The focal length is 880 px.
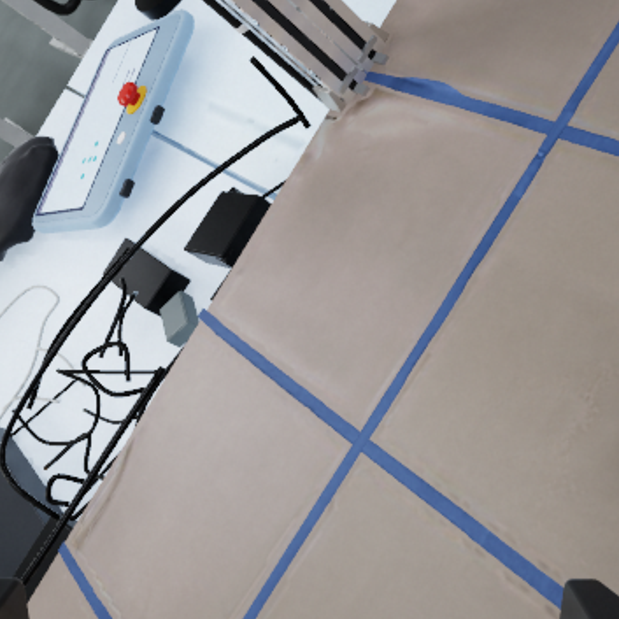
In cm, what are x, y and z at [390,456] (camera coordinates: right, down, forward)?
(5.3, 9.6, 56.6)

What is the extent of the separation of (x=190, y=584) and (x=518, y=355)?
30.0 cm

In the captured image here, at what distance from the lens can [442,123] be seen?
2.170 feet

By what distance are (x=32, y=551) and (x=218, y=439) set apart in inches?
11.71

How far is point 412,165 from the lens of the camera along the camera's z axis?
66.5cm

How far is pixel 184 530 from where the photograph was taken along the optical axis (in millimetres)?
672

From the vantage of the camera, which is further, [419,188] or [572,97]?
[419,188]

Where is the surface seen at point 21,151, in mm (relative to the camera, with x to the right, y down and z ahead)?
(-409, -224, 1263)

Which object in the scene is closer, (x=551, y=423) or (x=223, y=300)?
(x=551, y=423)

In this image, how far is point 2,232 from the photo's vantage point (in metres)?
1.230

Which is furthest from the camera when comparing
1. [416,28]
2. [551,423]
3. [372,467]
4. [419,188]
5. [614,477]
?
[416,28]

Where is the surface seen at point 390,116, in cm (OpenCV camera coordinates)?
(6.4, -15.4, 70.6)

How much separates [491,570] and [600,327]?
15.2 cm

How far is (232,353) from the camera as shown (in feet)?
2.363

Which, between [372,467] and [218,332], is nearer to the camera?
[372,467]

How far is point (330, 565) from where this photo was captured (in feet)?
1.847

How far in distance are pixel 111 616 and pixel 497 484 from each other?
1.161ft

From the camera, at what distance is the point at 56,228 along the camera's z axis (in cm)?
114.7

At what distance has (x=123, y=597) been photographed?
68.9 centimetres

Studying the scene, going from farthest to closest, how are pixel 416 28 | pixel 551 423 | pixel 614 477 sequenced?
pixel 416 28
pixel 551 423
pixel 614 477

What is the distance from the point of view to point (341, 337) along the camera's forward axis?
0.642 meters

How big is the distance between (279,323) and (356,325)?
0.271 feet

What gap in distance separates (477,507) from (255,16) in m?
0.401
